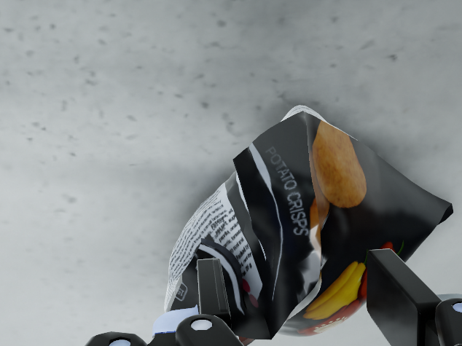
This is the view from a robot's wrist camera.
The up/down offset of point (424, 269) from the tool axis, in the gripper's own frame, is 2.0 inches down.
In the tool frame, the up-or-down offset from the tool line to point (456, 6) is 3.3 inches up.
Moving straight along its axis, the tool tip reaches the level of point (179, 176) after 2.8 inches.
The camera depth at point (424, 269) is 11.8 inches.
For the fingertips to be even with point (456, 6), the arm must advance 1.8 inches.
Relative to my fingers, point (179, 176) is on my left.
